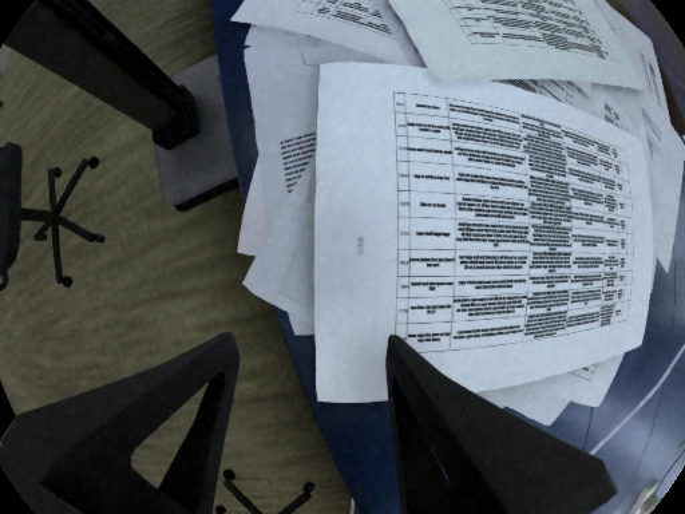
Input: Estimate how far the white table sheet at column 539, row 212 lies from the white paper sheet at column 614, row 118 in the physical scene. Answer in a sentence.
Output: The vector from the white paper sheet at column 614, row 118 to the white table sheet at column 539, row 212 has a length of 17.4 cm.
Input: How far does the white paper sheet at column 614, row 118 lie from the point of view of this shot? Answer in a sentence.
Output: The z-distance from the camera to the white paper sheet at column 614, row 118 is 15.2 cm.
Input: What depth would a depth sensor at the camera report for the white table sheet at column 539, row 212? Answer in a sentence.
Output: The white table sheet at column 539, row 212 lies at roughly 15.0 cm from the camera.
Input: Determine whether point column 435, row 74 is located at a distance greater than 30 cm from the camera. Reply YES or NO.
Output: NO
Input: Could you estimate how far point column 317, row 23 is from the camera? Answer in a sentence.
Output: The depth of point column 317, row 23 is 14.9 cm.
